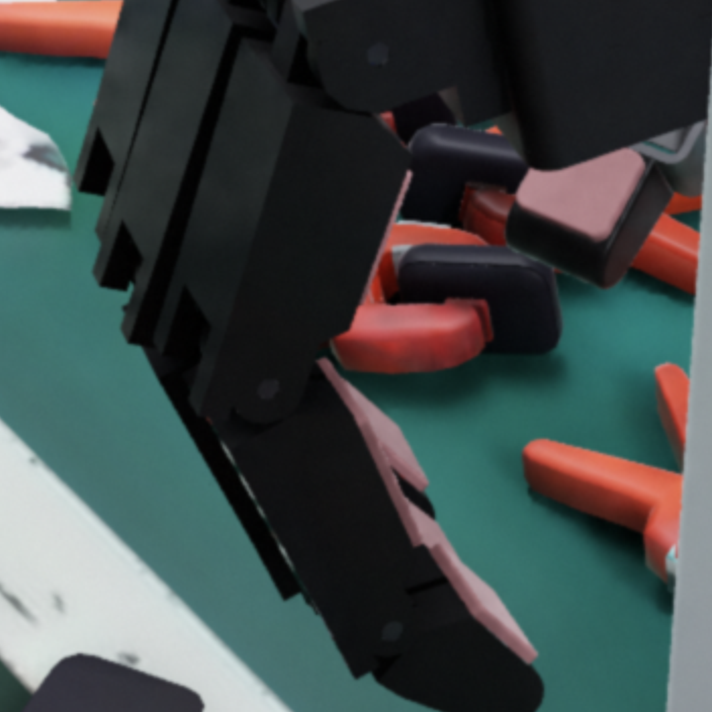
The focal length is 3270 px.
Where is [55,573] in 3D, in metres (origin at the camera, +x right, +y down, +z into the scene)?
(-0.074, 0.054, 0.808)

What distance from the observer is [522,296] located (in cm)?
82.8

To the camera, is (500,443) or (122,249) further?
(500,443)

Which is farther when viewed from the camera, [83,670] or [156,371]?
[83,670]

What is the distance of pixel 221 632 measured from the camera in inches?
31.31

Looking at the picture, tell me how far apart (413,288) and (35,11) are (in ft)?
0.518

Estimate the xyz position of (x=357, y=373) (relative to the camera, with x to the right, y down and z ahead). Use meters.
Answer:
(0.000, 0.004, 0.851)

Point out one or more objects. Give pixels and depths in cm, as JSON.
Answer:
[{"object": "red clamp", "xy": [65, 25], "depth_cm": 92.0}]

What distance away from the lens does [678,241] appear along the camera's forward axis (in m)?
0.856

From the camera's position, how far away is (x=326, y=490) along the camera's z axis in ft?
1.825

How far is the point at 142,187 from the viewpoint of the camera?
22.70 inches

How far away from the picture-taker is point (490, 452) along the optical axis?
83.3 cm

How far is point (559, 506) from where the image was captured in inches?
32.30

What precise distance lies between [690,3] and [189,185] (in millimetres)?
93

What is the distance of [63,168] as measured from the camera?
2.937 feet

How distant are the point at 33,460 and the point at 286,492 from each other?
28.7cm

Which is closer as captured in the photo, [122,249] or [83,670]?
[122,249]

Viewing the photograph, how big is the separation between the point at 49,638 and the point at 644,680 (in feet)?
0.474
